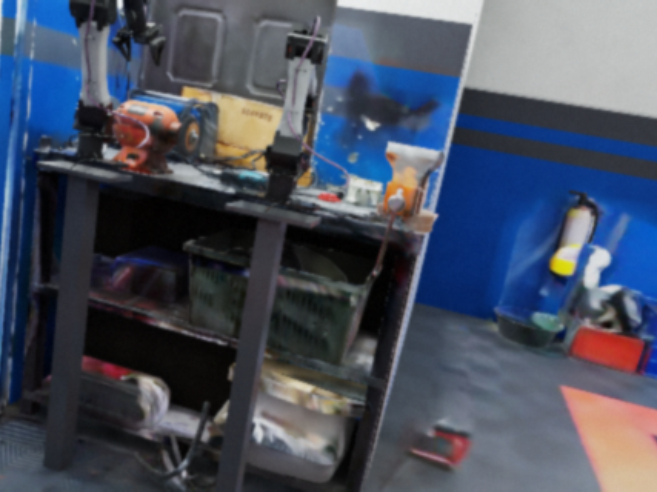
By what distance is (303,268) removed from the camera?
1.647m

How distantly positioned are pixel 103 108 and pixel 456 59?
3.599 feet

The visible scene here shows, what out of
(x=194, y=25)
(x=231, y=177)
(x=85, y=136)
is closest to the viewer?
(x=85, y=136)

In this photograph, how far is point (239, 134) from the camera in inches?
80.77

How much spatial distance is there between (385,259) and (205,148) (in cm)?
77.0

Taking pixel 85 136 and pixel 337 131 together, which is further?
pixel 337 131

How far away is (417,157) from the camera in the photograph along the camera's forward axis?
4.314ft

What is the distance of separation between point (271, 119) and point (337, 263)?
1.961 ft

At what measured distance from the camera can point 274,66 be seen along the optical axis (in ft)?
6.715

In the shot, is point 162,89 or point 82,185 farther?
point 162,89

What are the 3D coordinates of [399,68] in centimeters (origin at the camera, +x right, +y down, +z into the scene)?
(23.4, -58.7, 185.7)

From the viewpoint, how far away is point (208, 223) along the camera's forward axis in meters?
1.923

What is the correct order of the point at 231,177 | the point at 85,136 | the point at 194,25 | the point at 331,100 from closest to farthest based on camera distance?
the point at 85,136
the point at 231,177
the point at 331,100
the point at 194,25

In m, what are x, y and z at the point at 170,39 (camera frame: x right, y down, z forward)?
(-0.607, -0.793, 2.119)

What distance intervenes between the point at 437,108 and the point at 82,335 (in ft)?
4.260

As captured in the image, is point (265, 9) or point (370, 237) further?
point (265, 9)

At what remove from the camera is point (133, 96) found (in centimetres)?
200.5

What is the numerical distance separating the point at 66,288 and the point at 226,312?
0.431 m

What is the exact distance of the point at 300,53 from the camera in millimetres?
1327

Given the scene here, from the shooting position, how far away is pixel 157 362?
1863 mm

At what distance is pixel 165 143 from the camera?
5.108 feet

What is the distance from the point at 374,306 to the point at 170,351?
69.7cm

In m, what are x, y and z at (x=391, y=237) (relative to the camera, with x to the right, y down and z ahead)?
(0.161, -0.022, 1.439)
